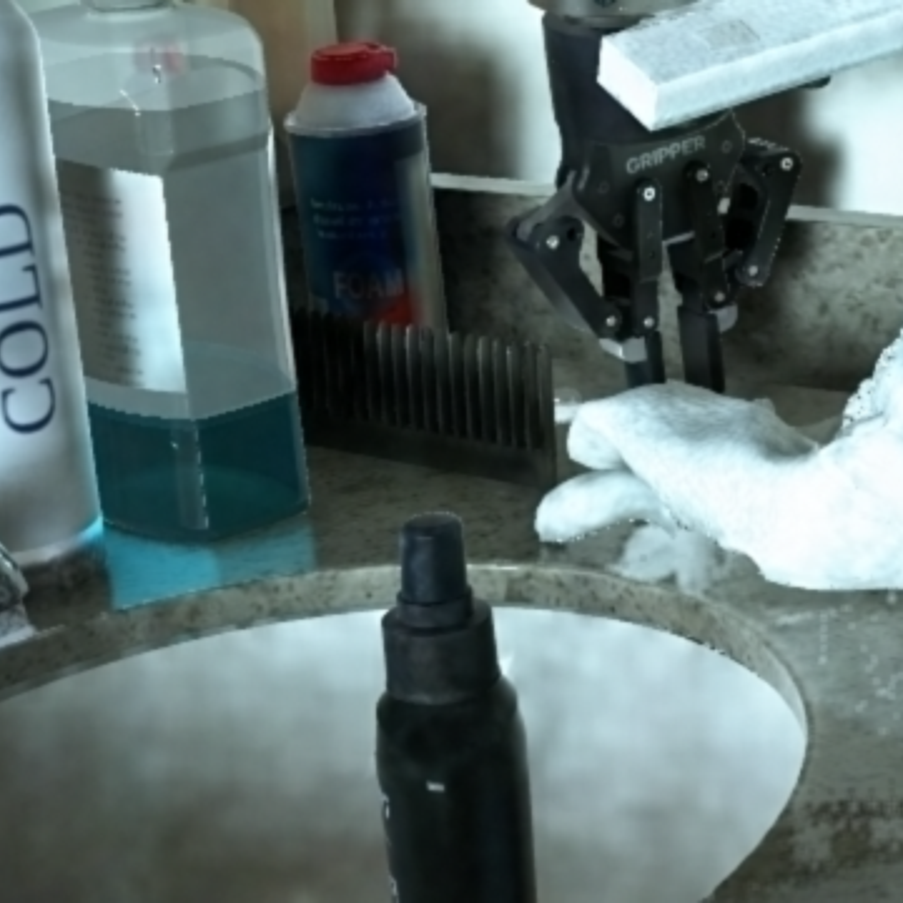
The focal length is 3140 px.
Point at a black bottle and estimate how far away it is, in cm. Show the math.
Location: (465, 808)
Endpoints: (378, 797), (529, 788)
Apparent size = √((529 - 378)² + (797 - 788)²) = 151 px
True size ≈ 3.6 cm
Distance from the camera = focal length · true size / apparent size = 3140 · 3.6 / 151 = 74.9 cm
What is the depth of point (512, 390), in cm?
128.3
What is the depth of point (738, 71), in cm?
118.3
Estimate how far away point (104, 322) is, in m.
1.24
